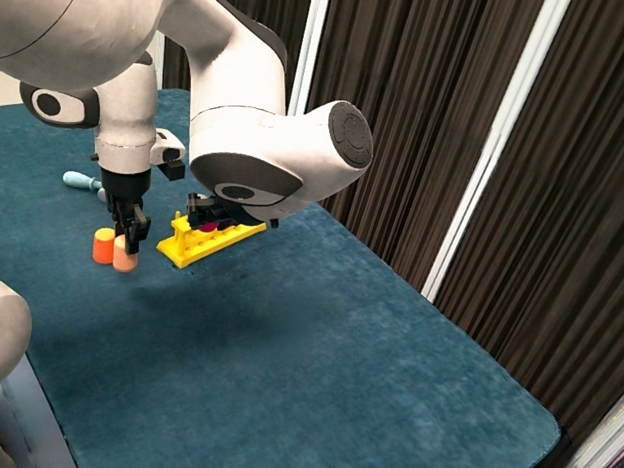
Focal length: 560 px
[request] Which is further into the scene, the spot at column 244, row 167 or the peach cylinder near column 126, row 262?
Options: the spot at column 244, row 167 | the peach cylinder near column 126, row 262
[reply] the peach cylinder near column 126, row 262
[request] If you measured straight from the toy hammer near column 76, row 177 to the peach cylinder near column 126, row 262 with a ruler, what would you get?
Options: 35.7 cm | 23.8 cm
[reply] 35.7 cm
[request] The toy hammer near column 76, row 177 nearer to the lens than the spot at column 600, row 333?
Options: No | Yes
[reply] No
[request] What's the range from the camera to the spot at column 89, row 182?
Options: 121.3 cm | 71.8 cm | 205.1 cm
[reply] 121.3 cm
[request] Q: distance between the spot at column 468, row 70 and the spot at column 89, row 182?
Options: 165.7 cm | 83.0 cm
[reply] 83.0 cm
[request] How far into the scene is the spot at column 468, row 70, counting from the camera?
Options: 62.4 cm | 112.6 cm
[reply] 112.6 cm
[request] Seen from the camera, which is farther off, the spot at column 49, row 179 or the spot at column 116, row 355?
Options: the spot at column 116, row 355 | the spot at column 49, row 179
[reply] the spot at column 49, row 179
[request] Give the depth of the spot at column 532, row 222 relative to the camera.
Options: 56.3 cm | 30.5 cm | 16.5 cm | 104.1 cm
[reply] 104.1 cm
